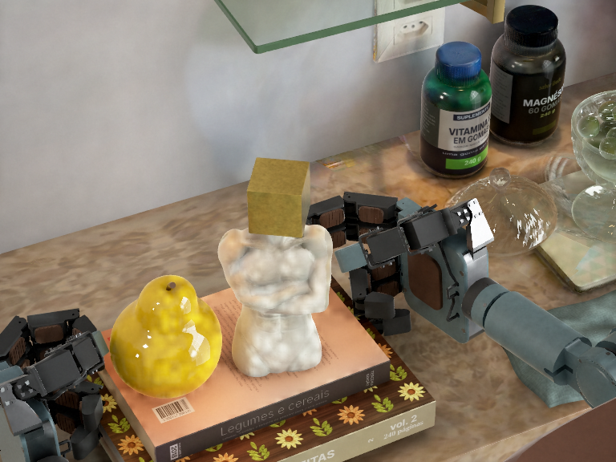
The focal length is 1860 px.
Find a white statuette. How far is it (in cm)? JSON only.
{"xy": [277, 257], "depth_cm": 155.5}
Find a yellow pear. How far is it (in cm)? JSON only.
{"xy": [170, 323], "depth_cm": 155.8}
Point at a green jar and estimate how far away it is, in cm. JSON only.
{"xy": [464, 111], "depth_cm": 188.9}
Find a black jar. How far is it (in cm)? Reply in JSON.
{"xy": [532, 122], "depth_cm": 196.2}
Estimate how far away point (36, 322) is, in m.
1.609
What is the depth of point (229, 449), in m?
1.595
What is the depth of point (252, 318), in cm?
159.6
